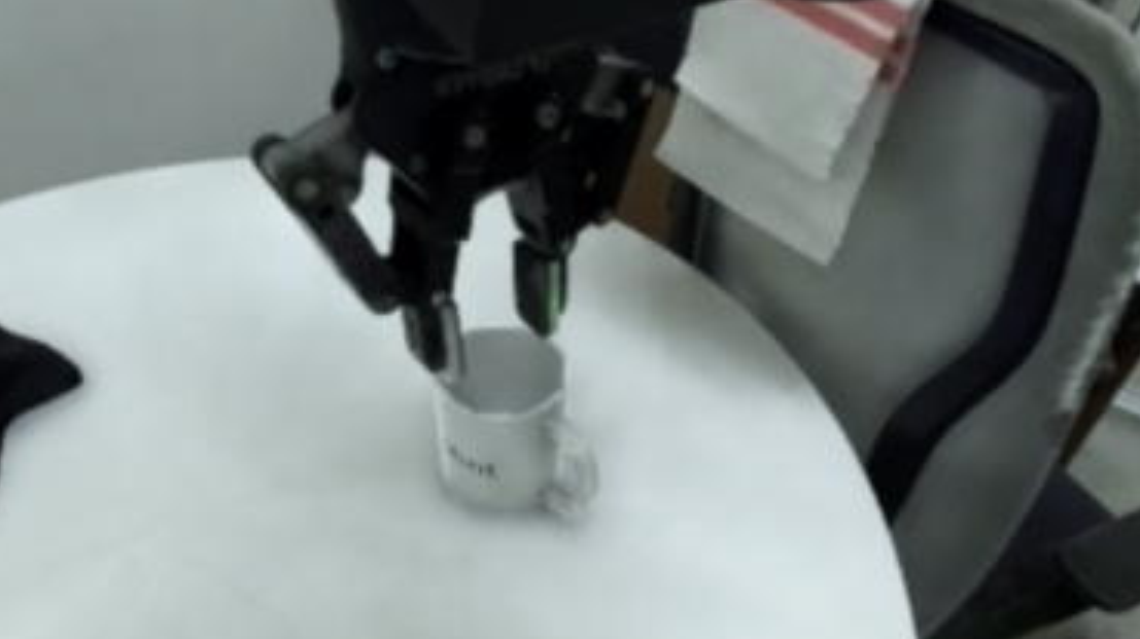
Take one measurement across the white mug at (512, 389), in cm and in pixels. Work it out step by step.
Actual span ≈ 12.4 cm
Edge pixels: (506, 324), (524, 512)
Span in pixels = sqrt((524 - 506)^2 + (512 - 324)^2) = 189 px
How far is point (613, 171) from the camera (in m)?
0.268
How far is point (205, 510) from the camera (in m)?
0.482
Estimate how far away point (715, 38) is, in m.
0.432
